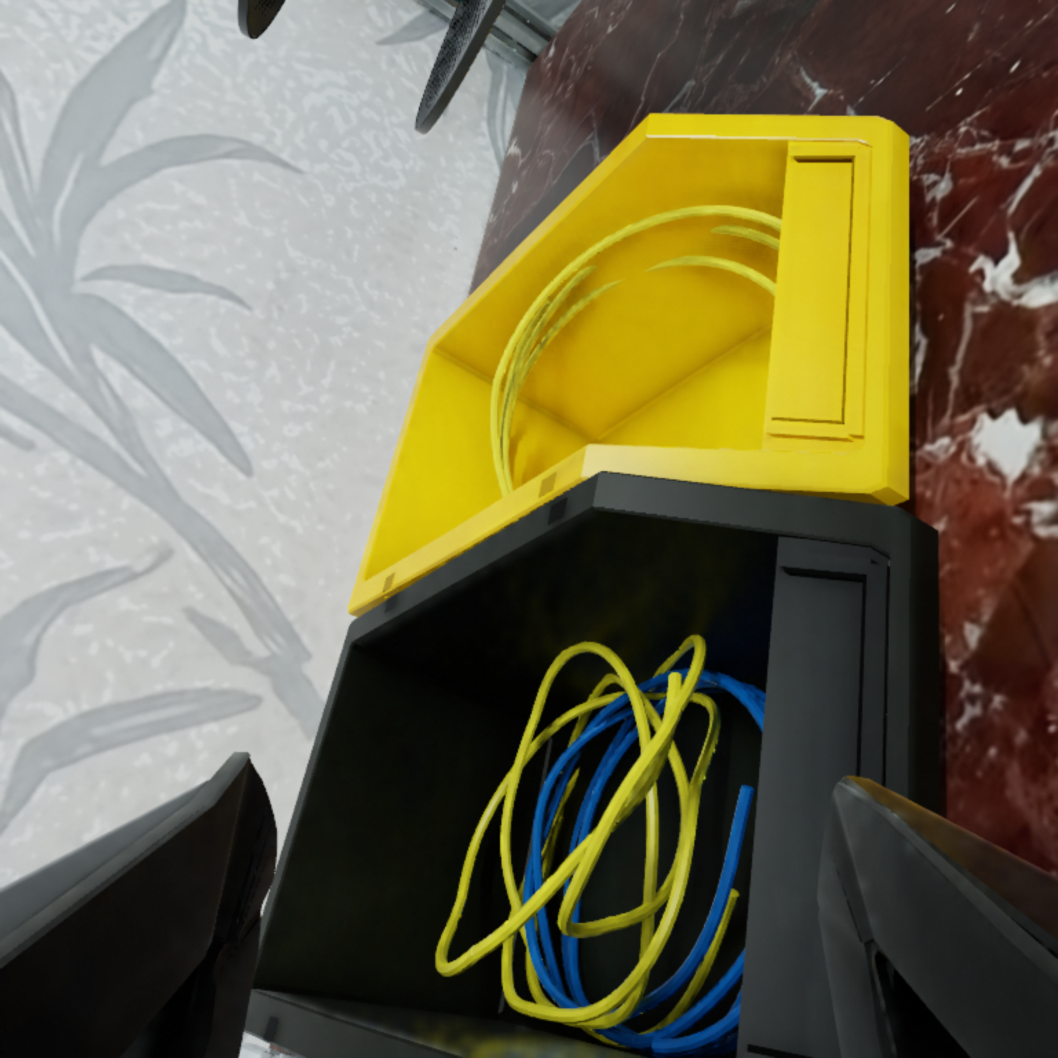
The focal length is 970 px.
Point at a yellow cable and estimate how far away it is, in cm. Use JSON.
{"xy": [635, 781], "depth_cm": 18.7}
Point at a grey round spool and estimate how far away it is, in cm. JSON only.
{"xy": [473, 28], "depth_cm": 28.6}
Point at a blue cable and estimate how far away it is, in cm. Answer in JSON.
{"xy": [601, 781], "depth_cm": 28.7}
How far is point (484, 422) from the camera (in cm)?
36.8
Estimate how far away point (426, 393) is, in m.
0.359
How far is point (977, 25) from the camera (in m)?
0.295
